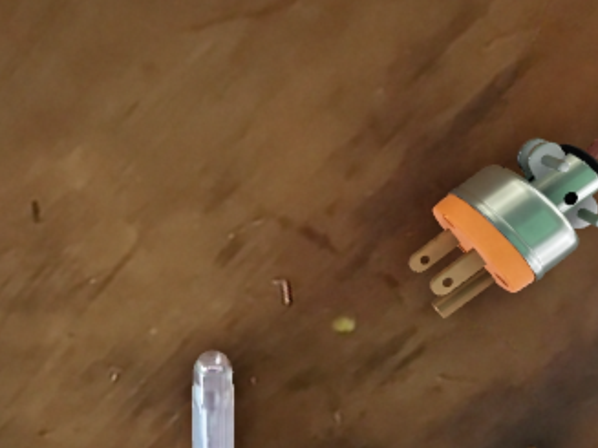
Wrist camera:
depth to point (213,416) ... 16 centimeters
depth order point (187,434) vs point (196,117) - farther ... point (187,434)
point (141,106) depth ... 14 centimeters
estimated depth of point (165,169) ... 15 centimeters
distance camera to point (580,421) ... 20 centimeters
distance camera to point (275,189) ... 16 centimeters
